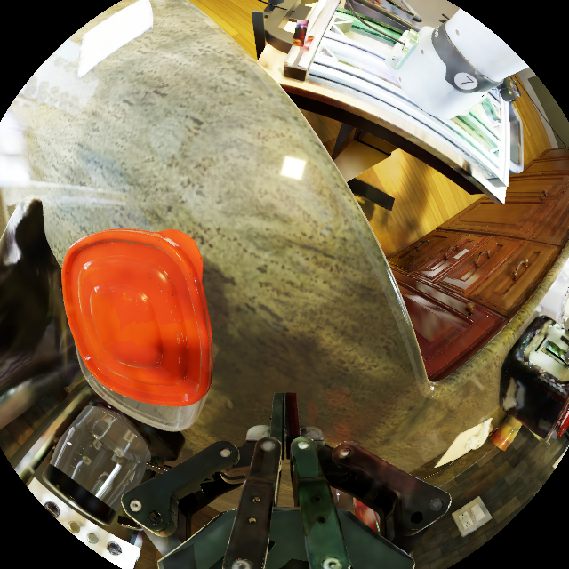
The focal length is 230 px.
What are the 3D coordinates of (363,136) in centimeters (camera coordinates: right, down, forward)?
(18.8, -35.4, 43.8)

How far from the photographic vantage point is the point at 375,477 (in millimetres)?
61

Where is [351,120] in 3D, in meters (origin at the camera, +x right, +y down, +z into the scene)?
(0.132, -0.323, 0.350)

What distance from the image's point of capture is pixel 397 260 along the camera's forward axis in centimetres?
95.4

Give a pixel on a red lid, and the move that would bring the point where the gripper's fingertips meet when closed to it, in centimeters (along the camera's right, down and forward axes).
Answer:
(124, 334), offset (-13.0, -3.4, 1.9)

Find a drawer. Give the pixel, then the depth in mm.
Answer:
[496,249], 536 mm

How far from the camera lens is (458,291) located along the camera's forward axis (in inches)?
20.53

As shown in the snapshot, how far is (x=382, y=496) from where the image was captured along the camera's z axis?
0.063 metres

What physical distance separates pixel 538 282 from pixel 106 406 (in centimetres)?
93.9

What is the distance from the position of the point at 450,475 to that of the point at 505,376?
1.633 feet

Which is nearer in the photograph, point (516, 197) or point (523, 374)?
point (523, 374)

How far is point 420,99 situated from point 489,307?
0.482 m

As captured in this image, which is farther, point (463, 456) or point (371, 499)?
point (463, 456)

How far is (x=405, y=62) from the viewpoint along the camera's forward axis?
0.633 feet

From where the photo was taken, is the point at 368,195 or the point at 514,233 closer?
the point at 514,233

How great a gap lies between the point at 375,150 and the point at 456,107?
279 millimetres

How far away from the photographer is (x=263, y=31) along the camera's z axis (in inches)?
8.11

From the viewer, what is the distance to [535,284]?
0.311 metres

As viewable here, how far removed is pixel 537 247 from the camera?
0.372 meters
